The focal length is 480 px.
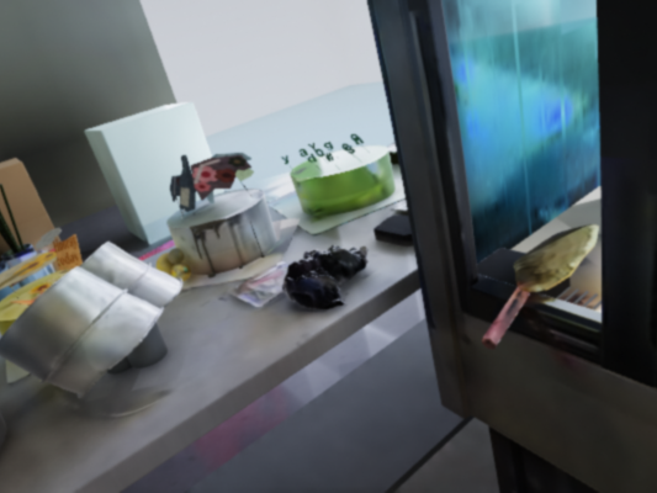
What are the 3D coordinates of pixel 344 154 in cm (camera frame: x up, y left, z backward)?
(21.3, -3.7, -111.6)

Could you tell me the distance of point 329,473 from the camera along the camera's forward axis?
1023 millimetres

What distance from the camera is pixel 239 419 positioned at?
1.524m

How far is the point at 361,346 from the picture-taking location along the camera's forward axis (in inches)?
67.37

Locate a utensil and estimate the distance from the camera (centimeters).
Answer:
(566, 259), 63.3 centimeters

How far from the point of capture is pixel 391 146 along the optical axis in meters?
1.266

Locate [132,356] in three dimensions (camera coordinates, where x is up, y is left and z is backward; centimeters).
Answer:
(-15.3, 27.2, -66.3)

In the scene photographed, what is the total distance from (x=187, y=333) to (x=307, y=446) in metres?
0.526

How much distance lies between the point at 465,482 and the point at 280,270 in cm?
73.0

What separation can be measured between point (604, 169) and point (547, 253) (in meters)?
0.230

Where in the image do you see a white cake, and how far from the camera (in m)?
(217, 253), 0.881 m

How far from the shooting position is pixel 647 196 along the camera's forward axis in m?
0.427

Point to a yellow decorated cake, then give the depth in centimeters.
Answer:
(11, 312), 76.6 centimeters

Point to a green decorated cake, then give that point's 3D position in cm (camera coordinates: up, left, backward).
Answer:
(337, 202), at (9.2, -1.8, -101.4)

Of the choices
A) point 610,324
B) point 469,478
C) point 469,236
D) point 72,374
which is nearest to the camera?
point 610,324

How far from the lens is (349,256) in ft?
2.446

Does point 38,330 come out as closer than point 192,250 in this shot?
Yes

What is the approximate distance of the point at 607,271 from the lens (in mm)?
490

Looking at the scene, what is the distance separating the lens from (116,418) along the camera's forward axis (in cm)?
58.4

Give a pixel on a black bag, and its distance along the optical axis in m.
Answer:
(330, 268), 0.726 m

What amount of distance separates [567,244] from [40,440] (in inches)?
28.61

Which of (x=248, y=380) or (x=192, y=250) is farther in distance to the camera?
(x=192, y=250)
